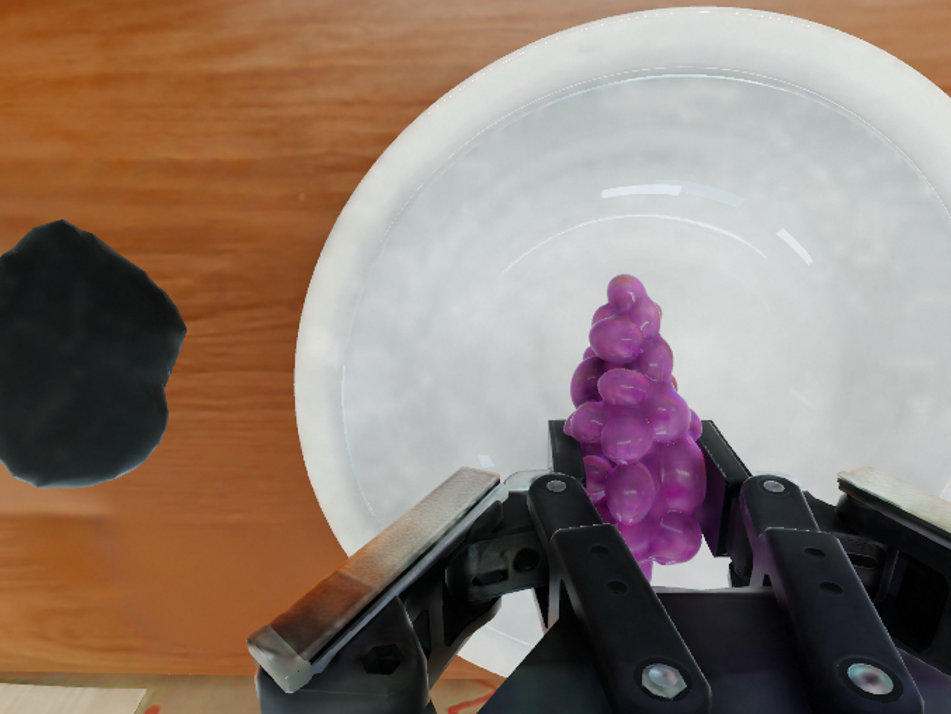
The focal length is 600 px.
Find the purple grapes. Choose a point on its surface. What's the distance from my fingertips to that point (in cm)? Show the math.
Where the fingertips would meet: pixel (627, 448), depth ≈ 17.2 cm
Purple grapes: pixel (624, 350), depth ≈ 14.2 cm
Ahead = object depth − fingertip depth = 14.2 − 17.2 = -3.0 cm
Right of the fingertips ≈ -0.6 cm
Down from the fingertips ≈ -2.4 cm
Straight-line distance = √(ahead² + right² + down²) = √((-3.0)² + (-0.6)² + (-2.4)²) = 3.9 cm
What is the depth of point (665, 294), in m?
0.222
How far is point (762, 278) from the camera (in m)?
0.211
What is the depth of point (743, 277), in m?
0.213
